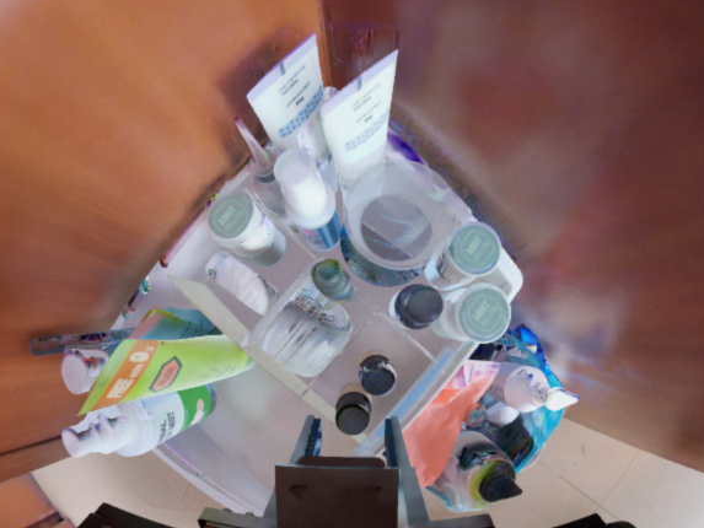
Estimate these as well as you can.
For the white cream tube at (366, 119) and the small black-capped bottle at (350, 409), which is farther from the camera? I think the small black-capped bottle.
Need to know the nearer one: the lime green tube at (127, 364) or the black capped white bottle at (412, 306). That would be the lime green tube.
From the clear plastic cup at (380, 210), how far is the spot at pixel (441, 463)? ~10.6 in
Looking at this photo, what's the depth of the clear plastic cup at (380, 210)? It's 6.8 in away.
Does the spot at pixel (333, 291) appear closer to the camera than the spot at pixel (262, 170) in this picture? Return a boolean. false
What's the camera's distance to the spot at pixel (322, 251)? About 9.8 in from the camera.
Compared with the spot at pixel (441, 463), is the spot at pixel (321, 214) closer to the camera? Return a boolean. true
